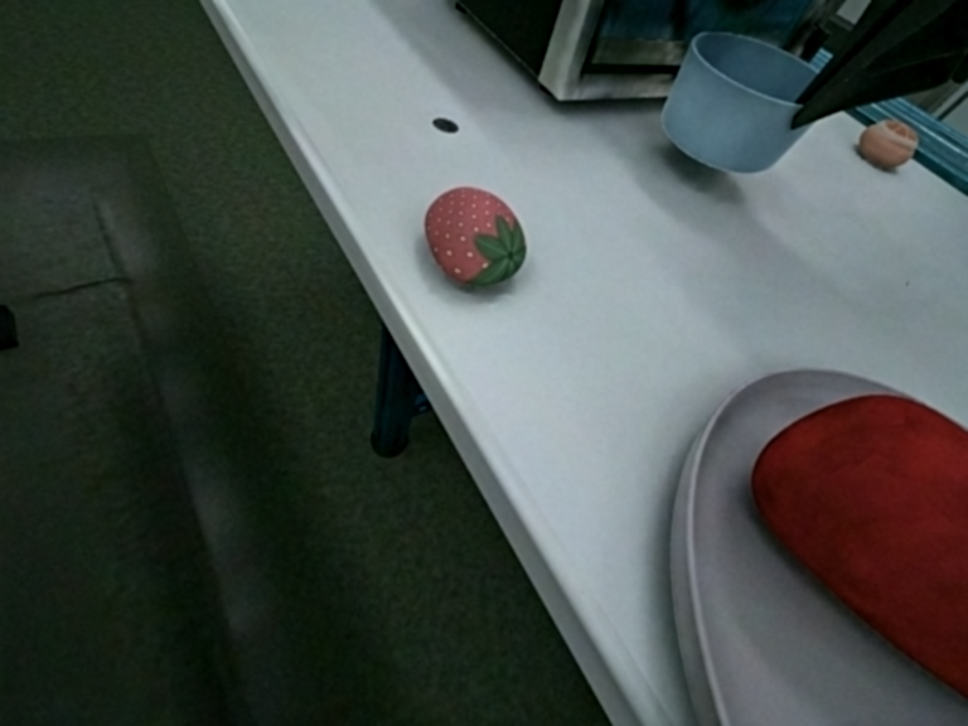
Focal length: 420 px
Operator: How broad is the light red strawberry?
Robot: 4.7 centimetres
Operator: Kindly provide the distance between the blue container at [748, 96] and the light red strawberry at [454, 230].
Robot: 23.2 centimetres
